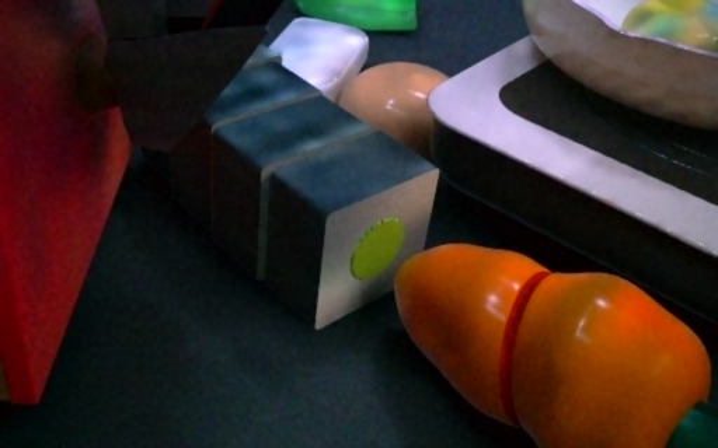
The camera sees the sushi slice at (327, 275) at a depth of 19.3 centimeters.
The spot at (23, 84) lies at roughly 13.9 centimeters from the camera.
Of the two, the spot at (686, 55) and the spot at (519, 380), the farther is the spot at (686, 55).
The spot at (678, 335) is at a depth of 15.6 centimeters.
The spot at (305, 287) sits 19.8 centimeters from the camera.
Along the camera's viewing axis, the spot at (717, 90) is 21.2 centimeters out.
